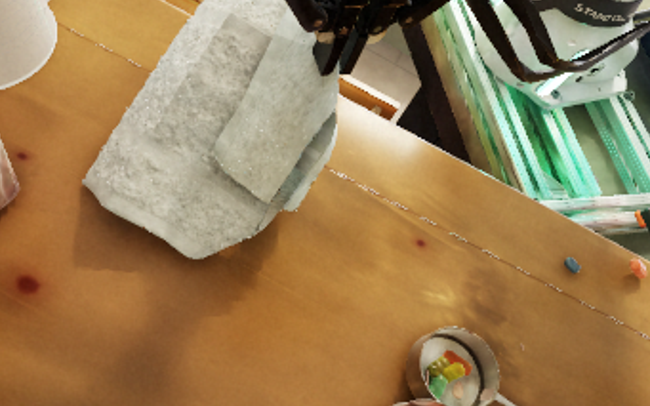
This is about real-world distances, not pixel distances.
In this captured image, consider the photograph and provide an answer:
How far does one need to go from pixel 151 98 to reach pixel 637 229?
0.595 m

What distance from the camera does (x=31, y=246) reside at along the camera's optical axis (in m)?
0.349

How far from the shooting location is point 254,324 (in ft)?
1.214

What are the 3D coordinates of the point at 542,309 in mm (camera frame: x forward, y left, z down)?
(448, -189, 94)

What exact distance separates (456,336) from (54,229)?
0.319 m

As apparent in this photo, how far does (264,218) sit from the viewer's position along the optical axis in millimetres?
370

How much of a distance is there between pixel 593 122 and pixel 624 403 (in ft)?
1.410

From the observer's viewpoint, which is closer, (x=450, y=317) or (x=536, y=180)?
(x=450, y=317)

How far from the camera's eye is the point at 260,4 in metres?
0.359

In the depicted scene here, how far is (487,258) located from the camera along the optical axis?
45.6 cm

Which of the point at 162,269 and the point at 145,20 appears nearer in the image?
the point at 162,269

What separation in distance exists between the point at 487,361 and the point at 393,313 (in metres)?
0.078

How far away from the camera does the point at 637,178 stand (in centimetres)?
68.1

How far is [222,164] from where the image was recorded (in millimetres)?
357

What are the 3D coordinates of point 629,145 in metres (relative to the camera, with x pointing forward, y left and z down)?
(0.676, -0.397, -0.074)

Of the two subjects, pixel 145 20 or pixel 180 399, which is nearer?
pixel 180 399

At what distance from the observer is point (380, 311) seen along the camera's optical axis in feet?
1.324

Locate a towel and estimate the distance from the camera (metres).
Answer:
[212, 126], 0.359 metres
